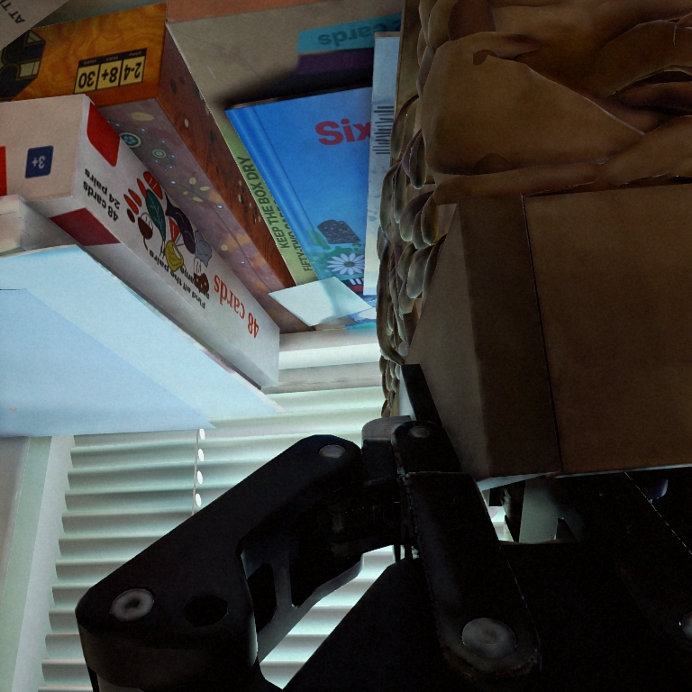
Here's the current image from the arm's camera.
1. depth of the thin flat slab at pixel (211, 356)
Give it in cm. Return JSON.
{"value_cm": 37.5}
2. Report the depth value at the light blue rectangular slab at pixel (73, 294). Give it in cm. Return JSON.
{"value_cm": 28.5}
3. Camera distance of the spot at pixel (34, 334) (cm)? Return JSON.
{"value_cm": 33.4}
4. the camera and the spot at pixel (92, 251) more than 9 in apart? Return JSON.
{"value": true}
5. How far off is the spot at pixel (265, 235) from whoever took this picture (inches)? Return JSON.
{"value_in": 15.8}
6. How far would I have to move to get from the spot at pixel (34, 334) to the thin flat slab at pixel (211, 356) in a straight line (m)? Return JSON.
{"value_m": 0.095}
